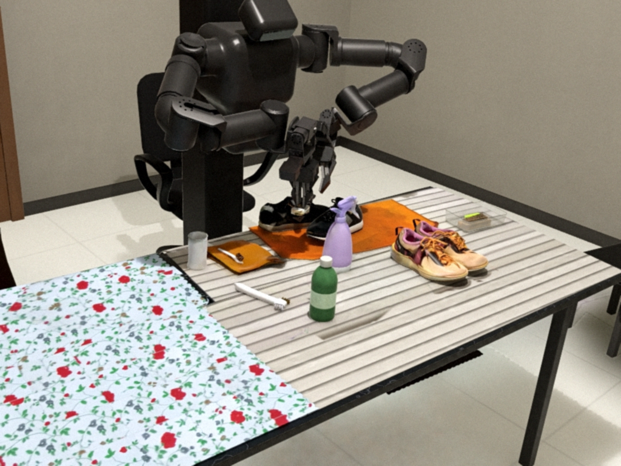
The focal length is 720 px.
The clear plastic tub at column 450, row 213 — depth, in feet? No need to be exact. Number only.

8

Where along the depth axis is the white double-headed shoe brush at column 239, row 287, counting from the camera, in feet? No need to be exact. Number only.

6

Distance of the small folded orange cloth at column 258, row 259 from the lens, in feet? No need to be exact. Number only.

7

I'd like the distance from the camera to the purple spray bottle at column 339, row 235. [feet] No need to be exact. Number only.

6

